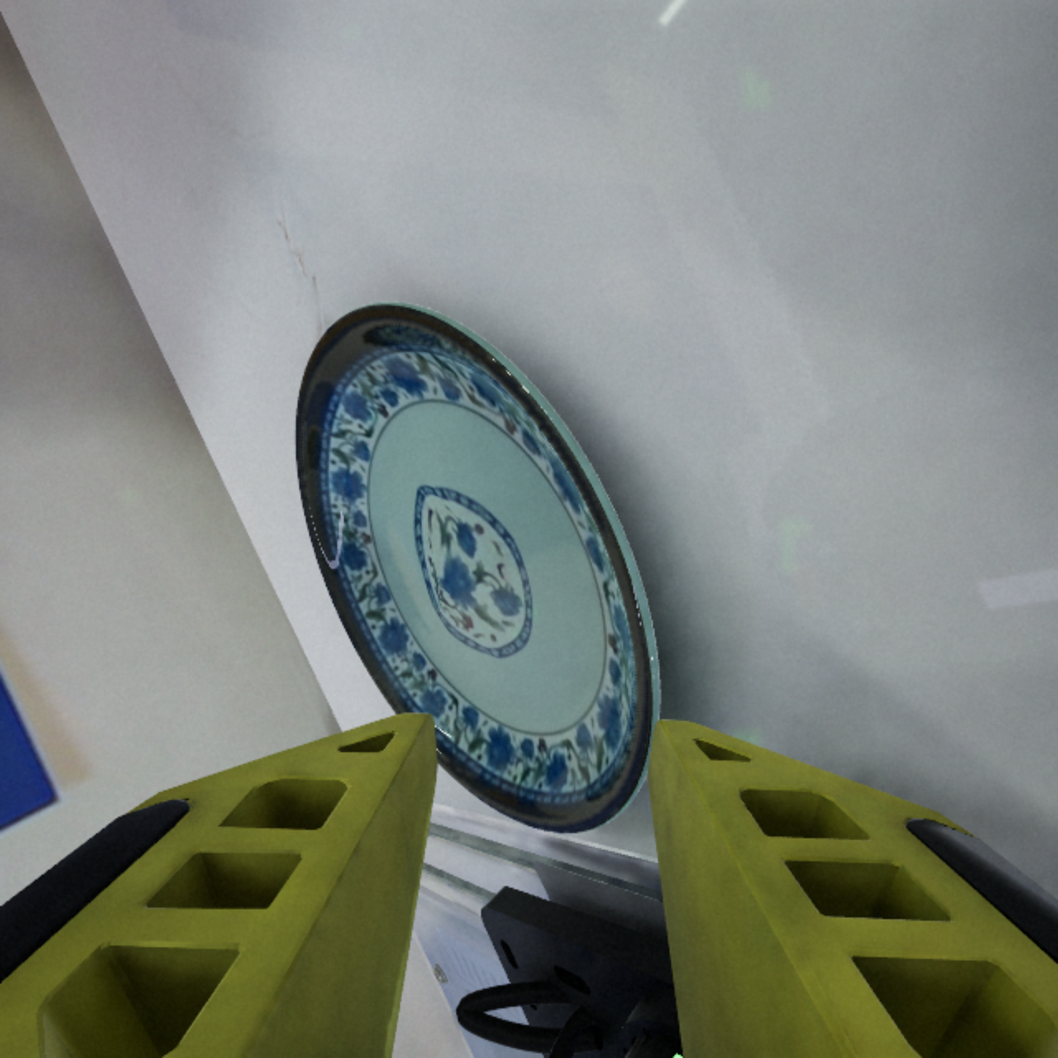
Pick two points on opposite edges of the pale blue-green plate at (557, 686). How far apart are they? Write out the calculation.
Actual size ≈ 14.0 cm
Edge pixels: (350, 311), (606, 823)
Apparent size = √((606 - 350)² + (823 - 311)²) = 572 px
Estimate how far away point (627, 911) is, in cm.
17.8
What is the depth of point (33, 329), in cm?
35.6
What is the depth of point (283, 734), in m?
0.375
